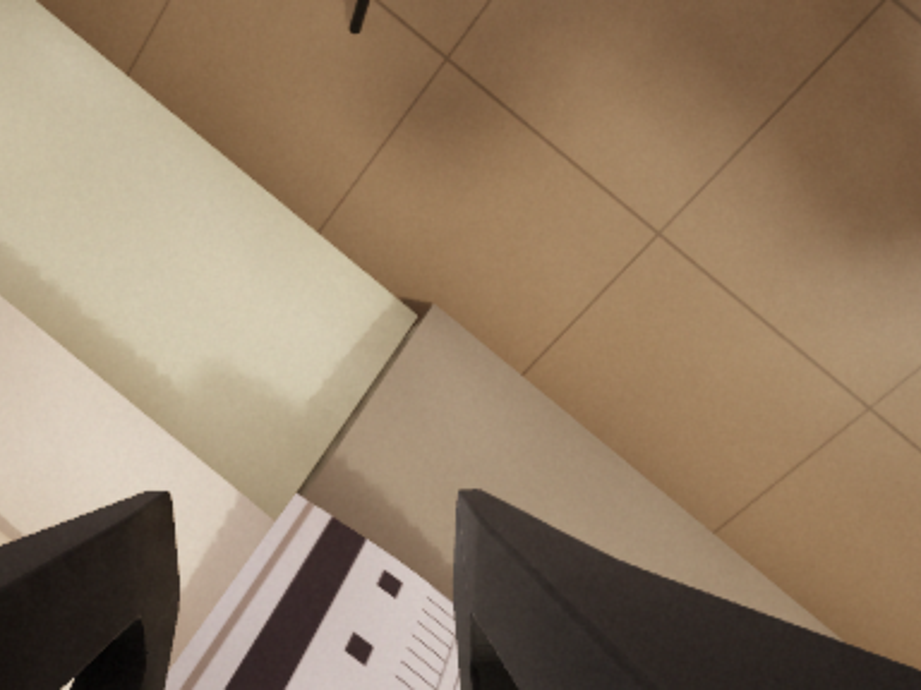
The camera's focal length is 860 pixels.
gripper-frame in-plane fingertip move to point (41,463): left: 0.167 m, then down: 0.168 m
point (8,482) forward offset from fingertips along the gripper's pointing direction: 0.305 m
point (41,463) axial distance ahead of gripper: 0.328 m
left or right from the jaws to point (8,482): left
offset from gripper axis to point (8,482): left: 0.176 m, then down: 0.166 m
